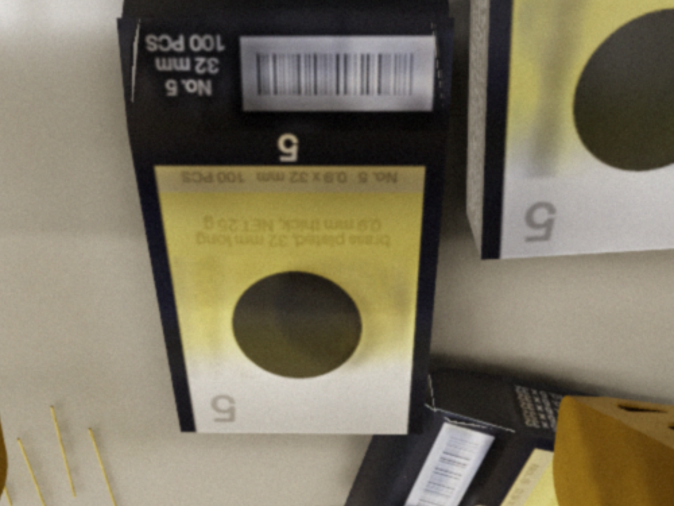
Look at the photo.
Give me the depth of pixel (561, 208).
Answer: 4.5 inches.
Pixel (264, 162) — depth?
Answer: 4.3 inches.
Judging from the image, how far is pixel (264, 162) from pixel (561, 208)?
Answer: 1.9 inches.
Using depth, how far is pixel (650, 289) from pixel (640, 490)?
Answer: 3.3 inches.
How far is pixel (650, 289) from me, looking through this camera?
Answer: 5.6 inches.
